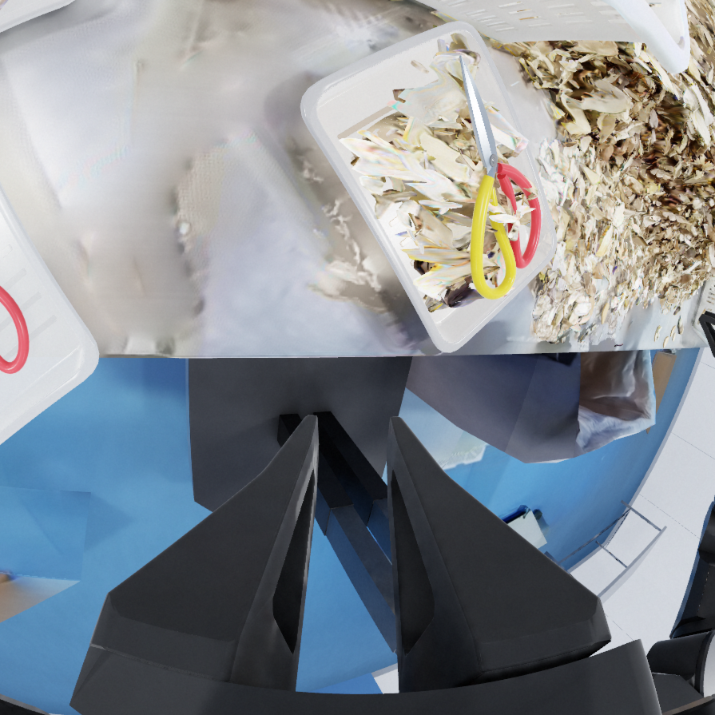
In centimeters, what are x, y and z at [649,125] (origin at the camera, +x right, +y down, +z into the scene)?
(38.8, -29.4, 33.8)

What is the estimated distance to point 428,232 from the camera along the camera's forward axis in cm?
27.2

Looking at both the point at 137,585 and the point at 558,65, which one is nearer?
the point at 137,585

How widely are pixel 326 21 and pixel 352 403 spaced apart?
0.93 m

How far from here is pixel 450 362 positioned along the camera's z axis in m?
1.01

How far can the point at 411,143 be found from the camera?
0.23m

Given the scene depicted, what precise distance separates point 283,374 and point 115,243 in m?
0.72

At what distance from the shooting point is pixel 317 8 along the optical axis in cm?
20.7

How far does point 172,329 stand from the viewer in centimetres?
26.5

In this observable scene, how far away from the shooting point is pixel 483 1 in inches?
7.70

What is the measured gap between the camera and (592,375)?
3.586 ft

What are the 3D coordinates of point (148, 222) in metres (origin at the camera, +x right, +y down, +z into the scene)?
(-0.144, -0.092, 0.227)

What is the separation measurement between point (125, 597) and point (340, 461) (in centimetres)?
85.8

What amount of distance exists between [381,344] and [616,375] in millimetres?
1041

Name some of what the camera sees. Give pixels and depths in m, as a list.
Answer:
- liner bag (618, 402): 1.032 m
- scissors (478, 125): 0.220 m

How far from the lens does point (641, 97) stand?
0.31 m

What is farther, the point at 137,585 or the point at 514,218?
the point at 514,218

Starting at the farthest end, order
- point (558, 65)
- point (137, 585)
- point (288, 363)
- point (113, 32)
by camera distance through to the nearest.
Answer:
point (288, 363) > point (558, 65) > point (113, 32) > point (137, 585)
